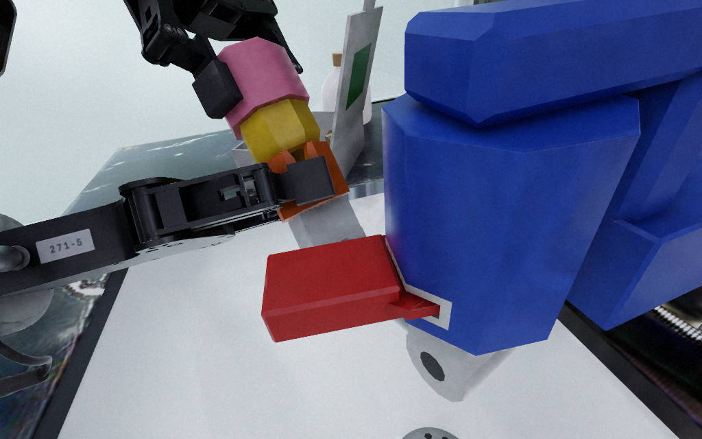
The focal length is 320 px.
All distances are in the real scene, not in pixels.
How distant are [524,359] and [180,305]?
1.047 feet

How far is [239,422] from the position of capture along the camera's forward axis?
291mm

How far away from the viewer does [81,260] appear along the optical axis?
0.425 ft

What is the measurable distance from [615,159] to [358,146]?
0.35m

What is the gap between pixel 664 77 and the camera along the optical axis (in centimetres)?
5.8

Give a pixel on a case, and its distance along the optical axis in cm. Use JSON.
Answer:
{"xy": [349, 142], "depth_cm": 35.6}

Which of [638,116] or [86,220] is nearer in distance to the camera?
[638,116]

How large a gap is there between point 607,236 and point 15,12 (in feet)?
0.91

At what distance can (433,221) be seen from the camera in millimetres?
60

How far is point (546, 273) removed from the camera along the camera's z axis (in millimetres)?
61

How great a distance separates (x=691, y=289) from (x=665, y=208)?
0.138 ft

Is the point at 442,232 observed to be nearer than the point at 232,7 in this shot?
Yes

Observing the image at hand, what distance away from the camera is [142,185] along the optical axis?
0.372ft

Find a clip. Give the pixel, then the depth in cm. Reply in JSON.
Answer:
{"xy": [340, 274], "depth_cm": 7.9}

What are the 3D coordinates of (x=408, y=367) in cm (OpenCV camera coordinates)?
(5.9, 15.1, 32.3)

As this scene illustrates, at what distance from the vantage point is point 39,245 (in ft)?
0.42

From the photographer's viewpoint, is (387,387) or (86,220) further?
(387,387)

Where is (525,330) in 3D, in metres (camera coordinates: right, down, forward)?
(0.040, 0.025, 0.072)

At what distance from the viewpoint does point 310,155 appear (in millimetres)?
150
